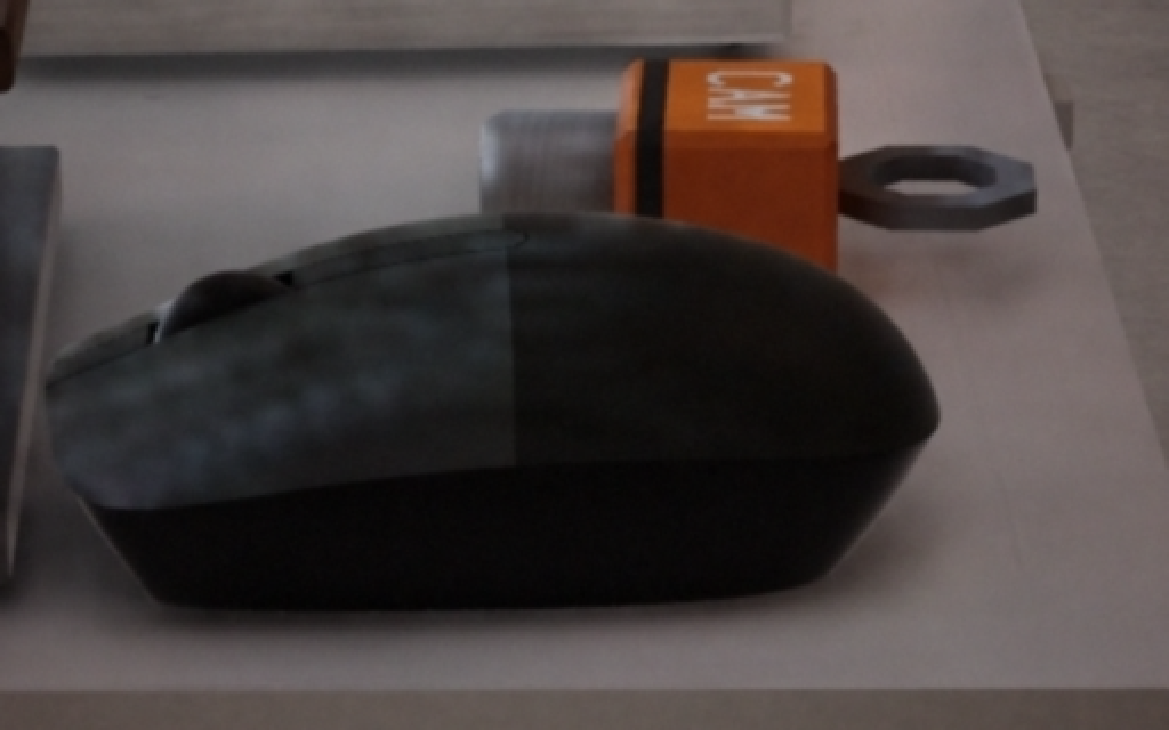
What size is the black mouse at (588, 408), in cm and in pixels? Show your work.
True span ≈ 11.0 cm
Opposite edges: (46, 422), (937, 399)
Span in the image = √((937 - 46)² + (422 - 399)²) = 891 px
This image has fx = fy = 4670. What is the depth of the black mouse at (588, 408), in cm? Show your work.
Depth = focal length · true span / span in the image = 4670 · 11.0 / 891 = 57.7 cm
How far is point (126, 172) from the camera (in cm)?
74.4
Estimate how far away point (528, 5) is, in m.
0.79
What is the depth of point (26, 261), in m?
0.66
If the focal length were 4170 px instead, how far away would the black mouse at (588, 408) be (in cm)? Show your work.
Depth = focal length · true span / span in the image = 4170 · 11.0 / 891 = 51.5 cm
